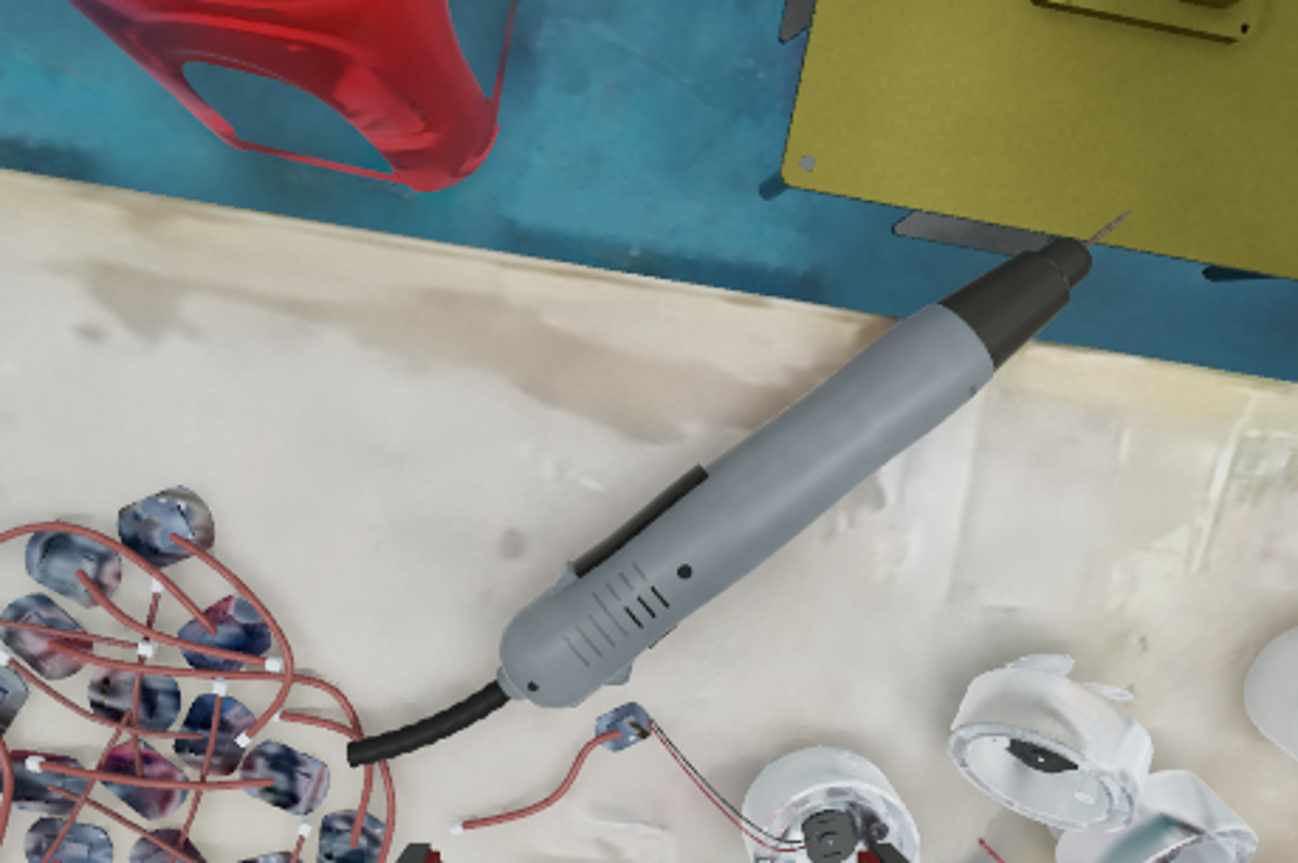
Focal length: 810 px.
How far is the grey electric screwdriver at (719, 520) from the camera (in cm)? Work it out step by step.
Physical span ≈ 23.0 cm
Endpoints: (465, 730), (1064, 237)
Span in pixels = √((1064 − 465)² + (730 − 237)²) = 776 px
Depth = focal length × physical span / span in pixels = 810 × 23.0 / 776 = 24.0 cm
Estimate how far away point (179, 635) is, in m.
0.270
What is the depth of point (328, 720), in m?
0.272
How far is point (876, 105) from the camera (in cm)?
64.7
